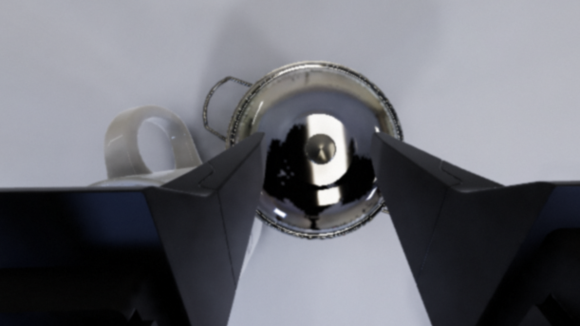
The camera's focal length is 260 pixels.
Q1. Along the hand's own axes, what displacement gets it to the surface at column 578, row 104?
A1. 230 mm right / 24 mm down / 102 mm forward

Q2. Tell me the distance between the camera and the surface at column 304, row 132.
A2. ~132 mm

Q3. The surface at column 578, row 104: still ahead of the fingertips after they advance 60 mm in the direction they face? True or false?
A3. True

